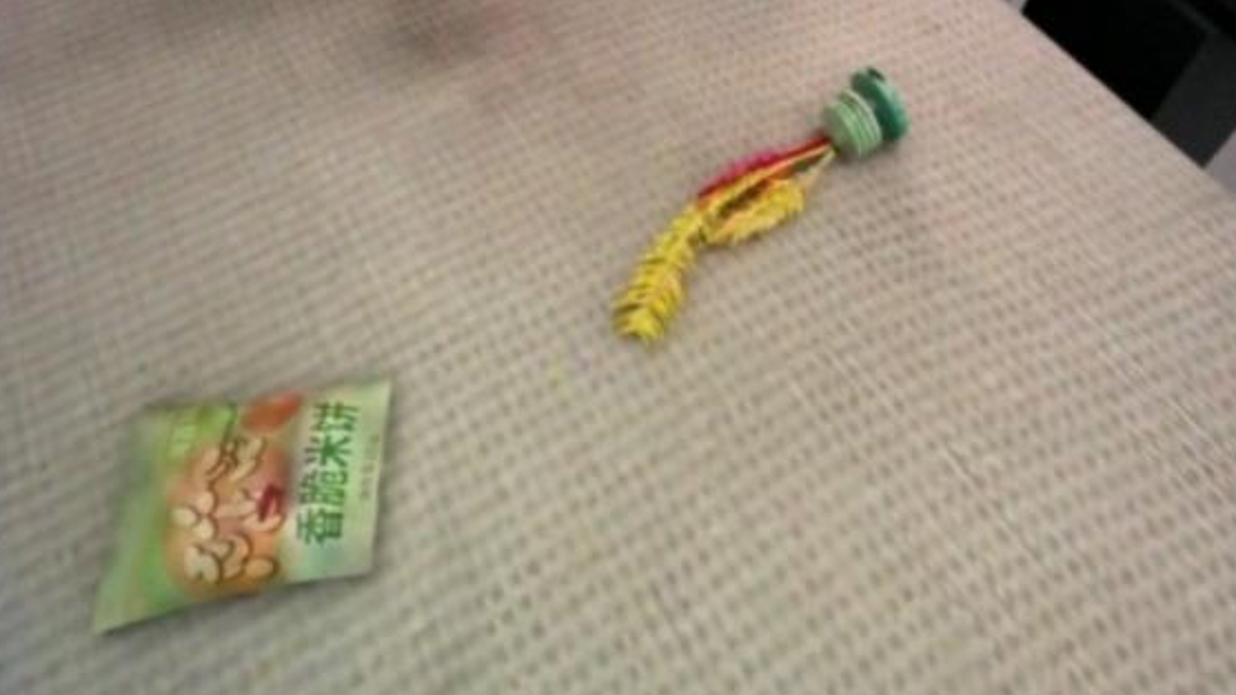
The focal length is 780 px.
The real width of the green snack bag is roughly 11 cm.
